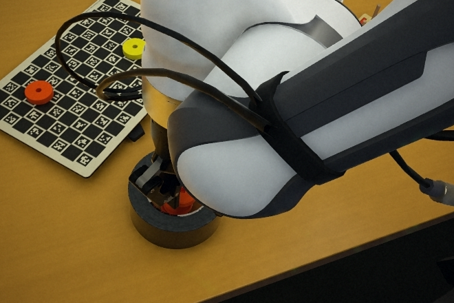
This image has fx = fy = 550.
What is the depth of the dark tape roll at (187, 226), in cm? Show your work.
Actual size ≈ 10.2 cm
Edge pixels: (129, 209), (211, 235)
Size in the image = √((211 - 129)² + (235 - 209)²) = 86 px
Distance = focal length × actual size / size in the image = 550 × 10.2 / 86 = 65.2 cm
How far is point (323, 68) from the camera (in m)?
0.27
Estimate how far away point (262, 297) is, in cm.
172.8
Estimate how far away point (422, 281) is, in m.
1.83
